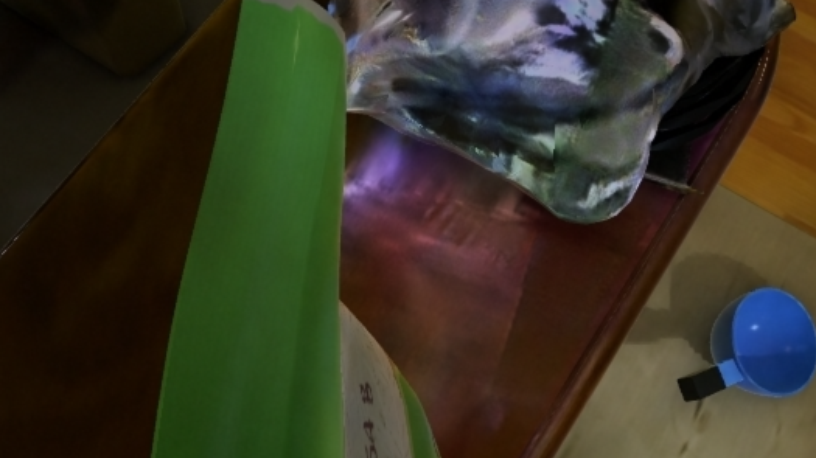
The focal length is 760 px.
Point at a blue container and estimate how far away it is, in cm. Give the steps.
Location: (771, 354)
Opposite edges: (744, 295), (750, 392)
Apparent size = √((750 − 744)² + (392 − 295)²) = 97 px
True size ≈ 5.9 cm
Distance from the camera = focal length × true size / apparent size = 760 × 5.9 / 97 = 46.2 cm
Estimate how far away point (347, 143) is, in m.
0.383
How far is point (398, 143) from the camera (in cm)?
38.3
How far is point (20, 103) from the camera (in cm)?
105.3
